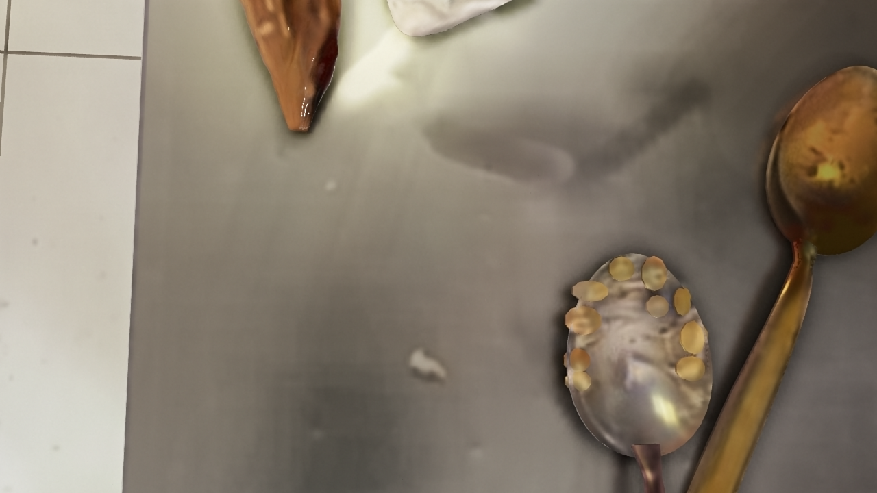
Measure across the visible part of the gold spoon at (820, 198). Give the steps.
Real size ~ 12.7 cm
Edges: (765, 423), (854, 66)
Size in the image = sqrt((854 - 765)**2 + (423 - 66)**2) = 368 px
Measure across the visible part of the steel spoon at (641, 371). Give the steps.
Real size ~ 6.0 cm
Edges: (596, 271), (677, 448)
Size in the image = sqrt((677 - 596)**2 + (448 - 271)**2) = 195 px
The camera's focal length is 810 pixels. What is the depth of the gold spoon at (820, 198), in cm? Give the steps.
Distance = focal length * real size / size in the image = 810 * 12.7 / 368 = 28.0 cm
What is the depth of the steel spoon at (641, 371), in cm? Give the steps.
Distance = focal length * real size / size in the image = 810 * 6.0 / 195 = 24.9 cm
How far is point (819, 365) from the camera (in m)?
0.272
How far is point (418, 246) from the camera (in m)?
0.259
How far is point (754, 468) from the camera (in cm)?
26.5
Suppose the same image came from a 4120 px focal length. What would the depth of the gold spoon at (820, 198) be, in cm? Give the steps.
Distance = focal length * real size / size in the image = 4120 * 12.7 / 368 = 142.2 cm
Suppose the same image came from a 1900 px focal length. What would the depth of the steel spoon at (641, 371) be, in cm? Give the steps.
Distance = focal length * real size / size in the image = 1900 * 6.0 / 195 = 58.5 cm
